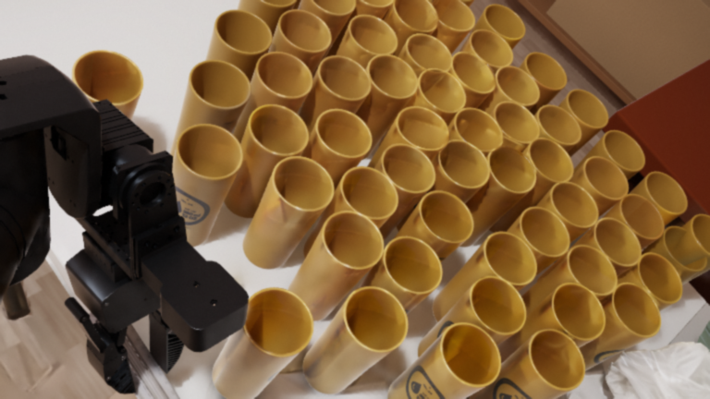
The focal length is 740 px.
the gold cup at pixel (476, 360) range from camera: 75.0 centimeters
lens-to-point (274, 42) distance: 86.7 centimeters
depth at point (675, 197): 98.0 centimeters
